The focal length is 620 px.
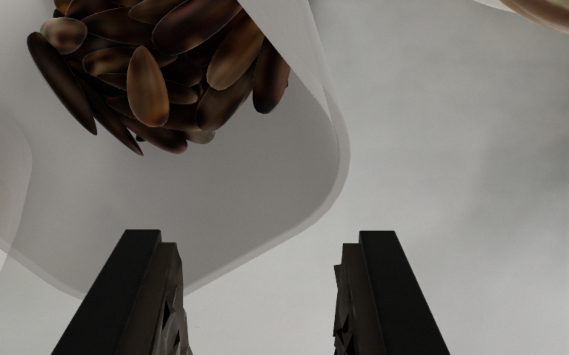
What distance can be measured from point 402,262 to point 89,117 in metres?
0.093

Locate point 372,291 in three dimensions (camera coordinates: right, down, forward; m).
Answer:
(0.009, 0.011, 0.061)

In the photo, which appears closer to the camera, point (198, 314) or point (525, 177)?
point (525, 177)

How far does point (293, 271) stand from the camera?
197 mm

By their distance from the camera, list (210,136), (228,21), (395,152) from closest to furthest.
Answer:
1. (228,21)
2. (210,136)
3. (395,152)

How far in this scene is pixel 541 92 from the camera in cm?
15.9

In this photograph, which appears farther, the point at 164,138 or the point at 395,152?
the point at 395,152

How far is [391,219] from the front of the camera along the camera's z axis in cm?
18.4

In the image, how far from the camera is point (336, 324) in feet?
0.235

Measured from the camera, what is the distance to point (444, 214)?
0.183 meters

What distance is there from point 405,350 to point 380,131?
11.8cm

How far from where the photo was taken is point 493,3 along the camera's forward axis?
0.325 ft

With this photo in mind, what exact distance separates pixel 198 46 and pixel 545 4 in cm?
7.1

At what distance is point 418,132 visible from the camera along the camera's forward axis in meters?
0.167

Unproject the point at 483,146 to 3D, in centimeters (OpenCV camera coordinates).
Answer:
(5.4, -0.9, 16.9)

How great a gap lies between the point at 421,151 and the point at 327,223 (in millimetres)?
36

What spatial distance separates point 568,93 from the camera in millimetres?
160
